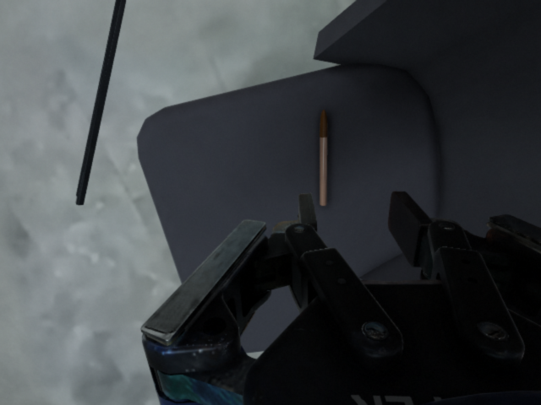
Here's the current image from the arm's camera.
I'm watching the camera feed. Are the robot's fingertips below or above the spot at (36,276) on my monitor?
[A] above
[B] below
A
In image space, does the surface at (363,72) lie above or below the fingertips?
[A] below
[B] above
B
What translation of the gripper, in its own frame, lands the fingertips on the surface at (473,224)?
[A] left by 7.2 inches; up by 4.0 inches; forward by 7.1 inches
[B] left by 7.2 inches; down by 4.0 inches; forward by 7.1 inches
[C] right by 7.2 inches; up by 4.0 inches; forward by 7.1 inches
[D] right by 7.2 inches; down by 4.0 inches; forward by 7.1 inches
D
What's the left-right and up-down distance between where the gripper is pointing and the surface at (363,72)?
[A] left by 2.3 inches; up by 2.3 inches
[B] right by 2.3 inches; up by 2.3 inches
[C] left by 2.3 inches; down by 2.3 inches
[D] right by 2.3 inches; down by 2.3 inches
B
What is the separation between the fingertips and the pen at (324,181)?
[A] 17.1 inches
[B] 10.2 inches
B
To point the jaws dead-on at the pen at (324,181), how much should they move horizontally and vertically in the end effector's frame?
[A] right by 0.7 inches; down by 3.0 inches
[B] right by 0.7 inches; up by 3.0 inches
A
